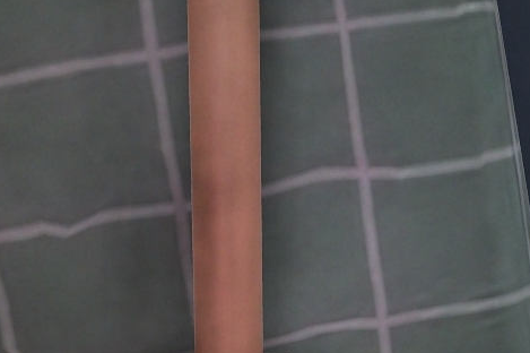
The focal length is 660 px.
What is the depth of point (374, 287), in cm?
17.4
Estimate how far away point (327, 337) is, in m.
0.174
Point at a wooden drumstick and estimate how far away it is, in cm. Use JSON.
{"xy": [215, 247], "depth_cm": 13.6}
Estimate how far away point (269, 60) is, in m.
0.165
